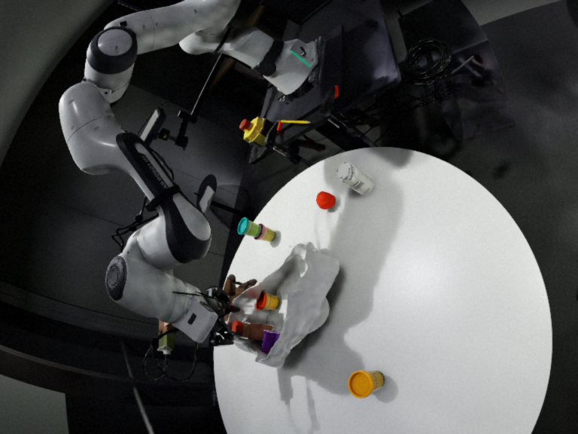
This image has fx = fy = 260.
The picture puts the spot at (95, 105) at a depth of 0.35 metres.
Going straight from the spot at (148, 273) to the white bag seen at (297, 290) covers 0.27 metres.
The picture puts the spot at (148, 273) at a depth of 0.37 metres.
The direct distance between the spot at (155, 361) and the jar seen at (252, 328) works out to 0.29 metres.
